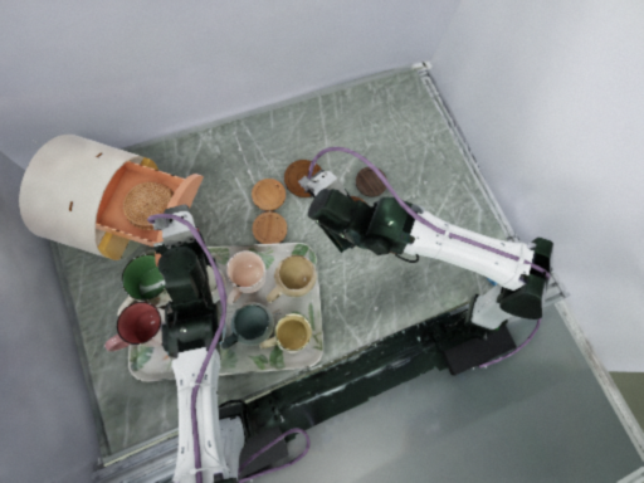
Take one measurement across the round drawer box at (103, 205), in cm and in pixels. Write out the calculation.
Actual span ≈ 22.5 cm
Edges: (89, 251), (122, 149)
Apparent span = √((122 − 89)² + (251 − 149)²) = 107 px
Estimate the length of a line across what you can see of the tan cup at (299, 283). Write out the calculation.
Actual span ≈ 9.6 cm
Edges: (274, 275), (313, 288)
Apparent span = √((313 − 274)² + (288 − 275)²) = 41 px
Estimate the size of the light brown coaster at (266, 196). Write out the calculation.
Actual span ≈ 9.0 cm
Edges: (251, 194), (285, 194)
Apparent span = 285 − 251 = 34 px
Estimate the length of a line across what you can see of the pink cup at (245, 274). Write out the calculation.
Actual span ≈ 9.9 cm
Edges: (245, 250), (245, 293)
Apparent span = 293 − 250 = 43 px
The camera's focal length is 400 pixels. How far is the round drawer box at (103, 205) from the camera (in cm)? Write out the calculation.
Distance = focal length × actual span / apparent span = 400 × 22.5 / 107 = 84.1 cm
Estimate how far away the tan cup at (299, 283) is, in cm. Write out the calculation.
Distance = focal length × actual span / apparent span = 400 × 9.6 / 41 = 93.7 cm
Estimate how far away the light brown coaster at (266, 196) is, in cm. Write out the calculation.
Distance = focal length × actual span / apparent span = 400 × 9.0 / 34 = 105.9 cm
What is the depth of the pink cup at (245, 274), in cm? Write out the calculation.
Distance = focal length × actual span / apparent span = 400 × 9.9 / 43 = 92.1 cm
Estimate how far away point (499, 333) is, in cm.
101.6
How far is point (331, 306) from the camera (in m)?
1.019
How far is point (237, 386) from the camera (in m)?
0.942
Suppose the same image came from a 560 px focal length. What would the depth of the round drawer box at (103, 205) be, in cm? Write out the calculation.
Distance = focal length × actual span / apparent span = 560 × 22.5 / 107 = 117.8 cm
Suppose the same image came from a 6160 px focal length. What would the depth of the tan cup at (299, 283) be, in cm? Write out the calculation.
Distance = focal length × actual span / apparent span = 6160 × 9.6 / 41 = 1442.3 cm
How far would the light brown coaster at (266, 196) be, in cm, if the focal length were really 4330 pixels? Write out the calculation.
Distance = focal length × actual span / apparent span = 4330 × 9.0 / 34 = 1146.2 cm
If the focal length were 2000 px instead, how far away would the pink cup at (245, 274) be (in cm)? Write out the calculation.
Distance = focal length × actual span / apparent span = 2000 × 9.9 / 43 = 460.5 cm
